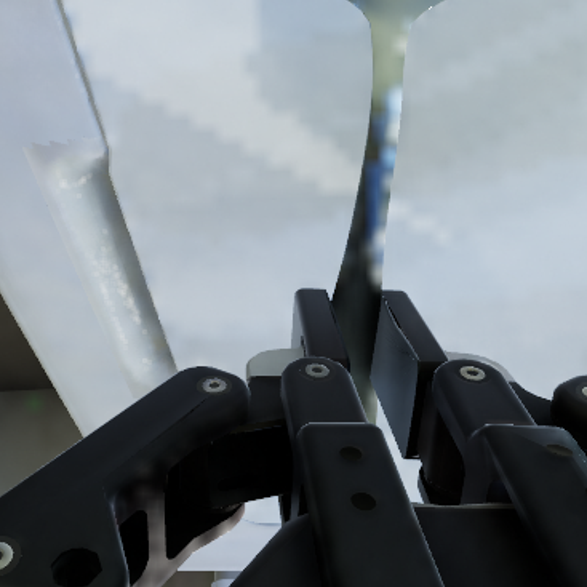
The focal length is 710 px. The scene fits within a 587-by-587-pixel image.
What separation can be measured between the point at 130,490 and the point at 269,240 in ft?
0.75

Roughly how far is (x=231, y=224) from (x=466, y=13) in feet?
0.41

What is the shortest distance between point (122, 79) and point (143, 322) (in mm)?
152

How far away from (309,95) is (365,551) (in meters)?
0.21

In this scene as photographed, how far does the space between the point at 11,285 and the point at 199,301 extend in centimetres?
9.4

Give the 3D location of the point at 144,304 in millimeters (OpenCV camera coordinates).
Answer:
(-79, 6, 366)

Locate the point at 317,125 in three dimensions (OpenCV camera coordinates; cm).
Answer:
(0.8, -6.5, 27.8)

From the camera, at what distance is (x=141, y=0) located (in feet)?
0.78

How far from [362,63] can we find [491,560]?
20.4 centimetres

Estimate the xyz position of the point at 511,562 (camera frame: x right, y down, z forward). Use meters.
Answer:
(0.026, 0.033, 0.092)

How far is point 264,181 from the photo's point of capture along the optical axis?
0.971 feet

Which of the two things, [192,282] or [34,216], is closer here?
[34,216]

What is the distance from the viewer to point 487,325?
1.202ft

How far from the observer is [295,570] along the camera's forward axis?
0.09m

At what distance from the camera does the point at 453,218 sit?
0.32m

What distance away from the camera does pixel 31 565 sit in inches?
3.11

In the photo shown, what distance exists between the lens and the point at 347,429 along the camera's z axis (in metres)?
0.10

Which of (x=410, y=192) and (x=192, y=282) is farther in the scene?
(x=192, y=282)

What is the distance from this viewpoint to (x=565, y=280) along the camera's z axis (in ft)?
1.13

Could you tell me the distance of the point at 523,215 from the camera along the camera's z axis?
316 mm
